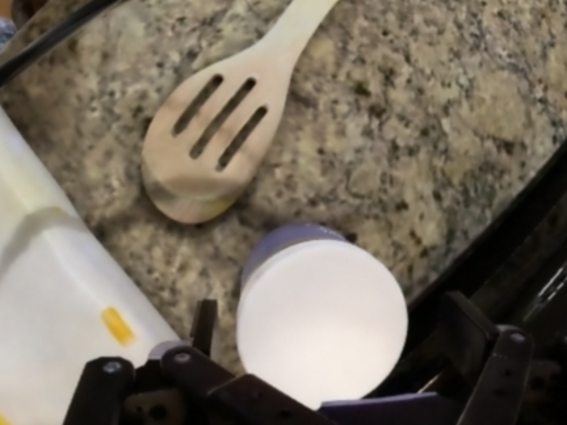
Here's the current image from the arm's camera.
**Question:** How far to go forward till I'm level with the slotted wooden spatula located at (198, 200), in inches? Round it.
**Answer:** About 2in.

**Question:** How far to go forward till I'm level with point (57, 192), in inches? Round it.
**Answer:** About 2in.

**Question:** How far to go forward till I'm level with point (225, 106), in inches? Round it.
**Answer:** About 3in.

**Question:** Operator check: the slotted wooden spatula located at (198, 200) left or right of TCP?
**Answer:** Left.

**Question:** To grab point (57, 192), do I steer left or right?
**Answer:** Left.

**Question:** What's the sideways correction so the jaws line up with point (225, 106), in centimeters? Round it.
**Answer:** Left: 4cm.

